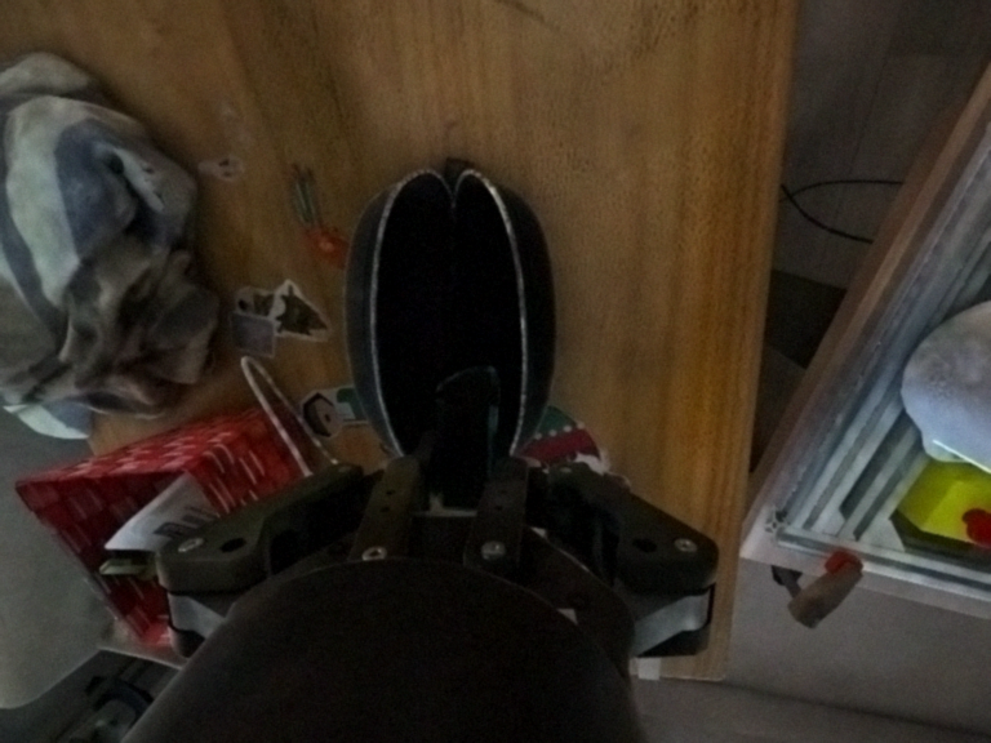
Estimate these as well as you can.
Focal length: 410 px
Input: lateral delta fingertips to the white cable at (x=257, y=390)
Reply in plain English.
Output: Roughly 118 mm to the left for the white cable at (x=257, y=390).
Input: how far is the white cable at (x=257, y=390) in front of gripper along the direction its pointing
Tell me briefly.
Output: Around 39 mm to go.
